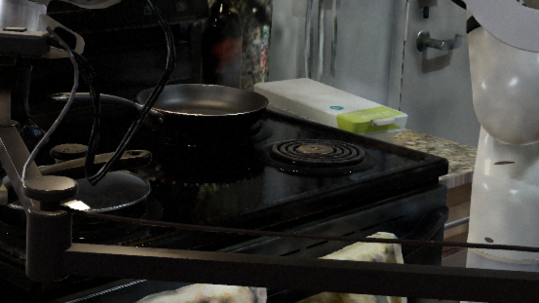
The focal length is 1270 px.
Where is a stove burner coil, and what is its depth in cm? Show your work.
Position in the image: (328, 150)
Edges: (274, 153), (364, 153)
Size in pixels = 364 - 274 = 90 px
Physical size ~ 14.2 cm
Depth = focal length * physical size / size in pixels = 1270 * 14.2 / 90 = 200.4 cm
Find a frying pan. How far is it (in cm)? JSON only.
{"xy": [203, 117], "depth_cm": 196.8}
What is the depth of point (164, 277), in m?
0.970
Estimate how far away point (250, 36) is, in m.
2.556
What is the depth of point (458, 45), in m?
3.069
